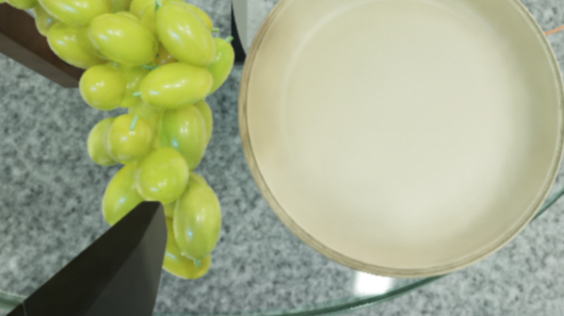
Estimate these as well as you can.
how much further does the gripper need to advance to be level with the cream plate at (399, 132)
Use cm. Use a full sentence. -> The along-axis distance from the fingertips to the cream plate at (399, 132) works out to 20.8cm.
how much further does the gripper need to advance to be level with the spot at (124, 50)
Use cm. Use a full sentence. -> The along-axis distance from the fingertips to the spot at (124, 50) works out to 13.5cm.
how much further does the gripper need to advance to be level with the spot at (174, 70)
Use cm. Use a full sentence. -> The along-axis distance from the fingertips to the spot at (174, 70) works out to 12.9cm.
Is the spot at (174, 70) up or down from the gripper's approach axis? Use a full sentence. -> In gripper coordinates, pointing straight at the spot at (174, 70) requires the gripper to move down.
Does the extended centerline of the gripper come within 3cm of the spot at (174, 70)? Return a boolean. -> False
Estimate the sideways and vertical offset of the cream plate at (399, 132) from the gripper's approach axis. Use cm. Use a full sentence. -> The in-plane displacement from the gripper axis to the cream plate at (399, 132) amounts to 4.1cm right and 11.1cm down.
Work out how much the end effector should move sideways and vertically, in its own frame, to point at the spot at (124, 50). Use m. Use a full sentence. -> Aligning the claw with the spot at (124, 50) in the tool frame takes 0.095m left and 0.021m down.
